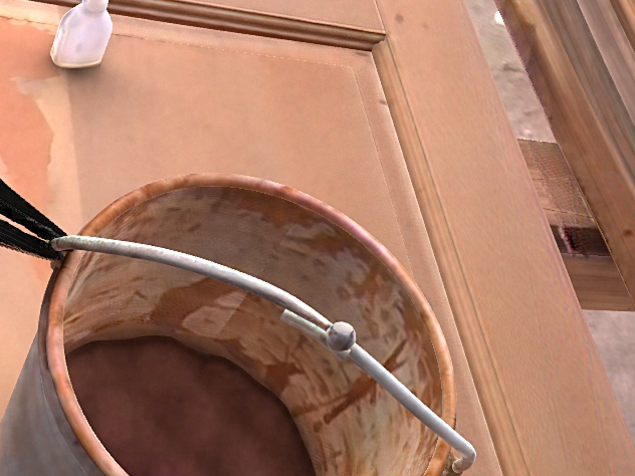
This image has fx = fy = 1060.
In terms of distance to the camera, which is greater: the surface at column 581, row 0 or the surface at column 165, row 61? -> The surface at column 581, row 0 is the farther one.
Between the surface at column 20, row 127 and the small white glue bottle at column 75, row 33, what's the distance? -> Straight line: 75 millimetres.
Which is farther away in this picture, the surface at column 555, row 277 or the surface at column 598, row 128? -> My answer is the surface at column 598, row 128.
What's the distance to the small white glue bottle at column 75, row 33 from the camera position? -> 709 millimetres, roughly.
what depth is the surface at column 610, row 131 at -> Roughly 956 millimetres from the viewpoint.
